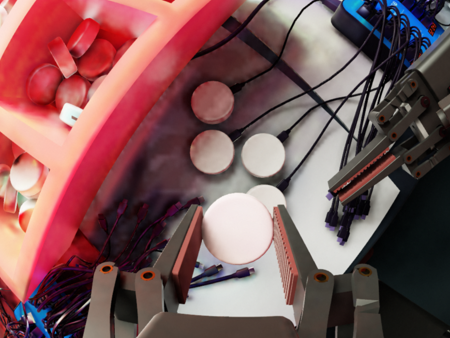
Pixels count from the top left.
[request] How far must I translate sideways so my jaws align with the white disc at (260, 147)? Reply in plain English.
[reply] Centering the tool tip on the white disc at (260, 147) calls for a sideways translation of 2.2 centimetres to the right.
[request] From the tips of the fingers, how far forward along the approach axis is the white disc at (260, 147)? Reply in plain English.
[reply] The gripper's remaining advance to be level with the white disc at (260, 147) is 10.8 centimetres.
